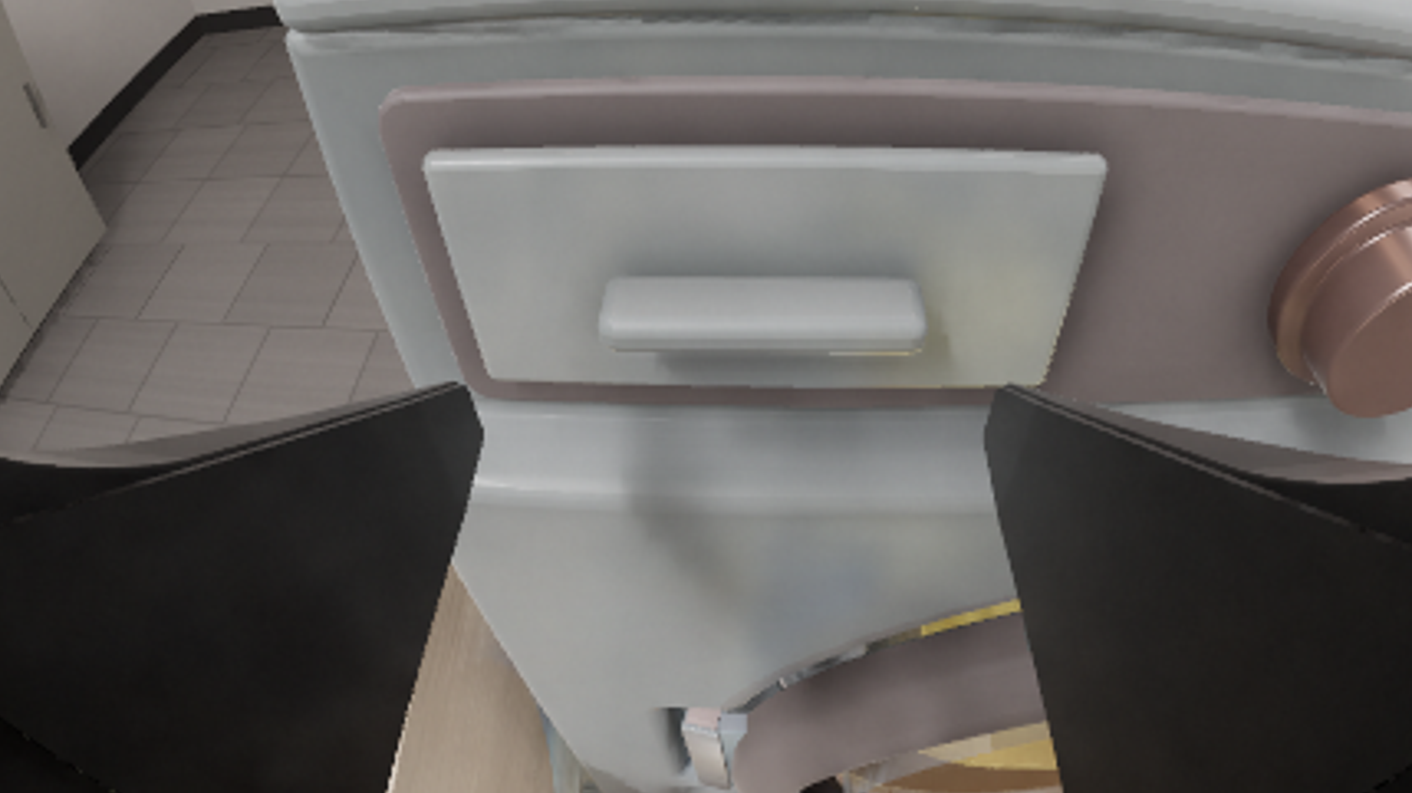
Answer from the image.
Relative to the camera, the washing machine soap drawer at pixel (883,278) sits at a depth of 14 centimeters.
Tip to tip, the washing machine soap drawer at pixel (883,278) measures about 10 centimeters.
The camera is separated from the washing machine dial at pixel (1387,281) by 12 centimeters.
